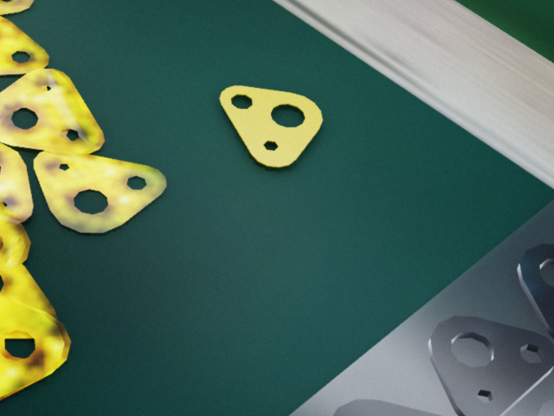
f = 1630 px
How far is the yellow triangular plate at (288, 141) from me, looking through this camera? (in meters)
Roughly 0.376 m.

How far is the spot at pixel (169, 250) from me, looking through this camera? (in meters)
Roughly 0.350 m.

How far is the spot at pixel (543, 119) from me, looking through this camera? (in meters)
Roughly 0.395 m.

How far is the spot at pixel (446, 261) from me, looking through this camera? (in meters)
Roughly 0.359 m.

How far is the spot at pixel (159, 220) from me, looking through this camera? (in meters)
Roughly 0.356 m.

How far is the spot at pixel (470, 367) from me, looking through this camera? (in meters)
Roughly 0.335 m.

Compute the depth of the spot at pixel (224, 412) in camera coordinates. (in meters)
Roughly 0.323 m.

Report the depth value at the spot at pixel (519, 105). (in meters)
Roughly 0.397 m.

